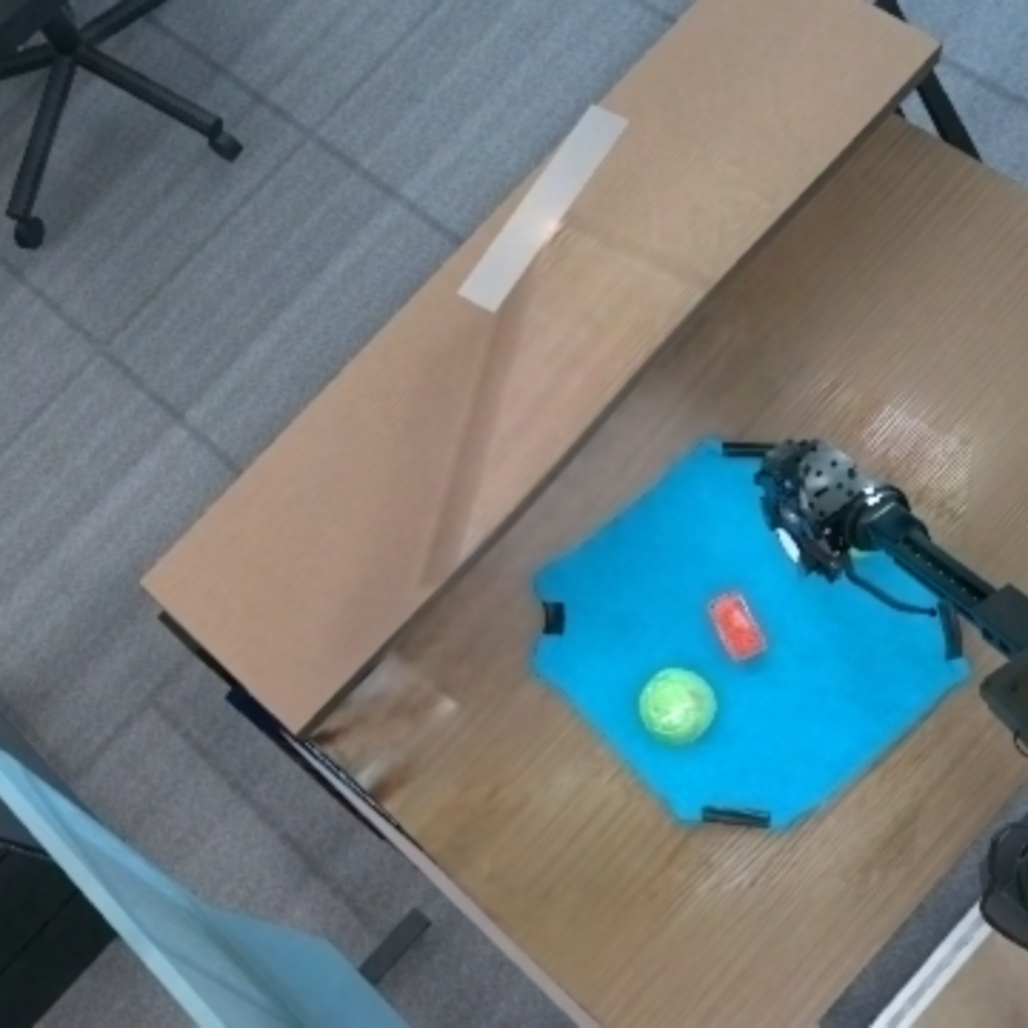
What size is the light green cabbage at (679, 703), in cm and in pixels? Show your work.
True span ~ 6.2 cm
Opposite edges: (651, 732), (703, 679)
Span in pixels = sqrt((703 - 651)**2 + (732 - 679)**2) = 74 px
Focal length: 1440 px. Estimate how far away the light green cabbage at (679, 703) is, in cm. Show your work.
Depth = focal length * true span / span in pixels = 1440 * 6.2 / 74 = 120.6 cm
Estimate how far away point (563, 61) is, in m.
2.33
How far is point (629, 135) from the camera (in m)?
1.27
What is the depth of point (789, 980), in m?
1.12
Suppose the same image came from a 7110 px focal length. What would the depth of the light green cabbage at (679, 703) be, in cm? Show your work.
Depth = focal length * true span / span in pixels = 7110 * 6.2 / 74 = 595.7 cm
